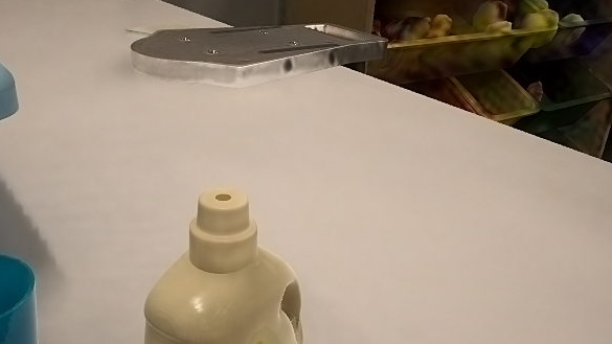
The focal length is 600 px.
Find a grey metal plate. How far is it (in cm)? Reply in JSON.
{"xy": [235, 69], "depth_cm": 55.0}
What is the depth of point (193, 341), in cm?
13.5
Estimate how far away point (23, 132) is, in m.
0.444
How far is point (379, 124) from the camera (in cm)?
47.4
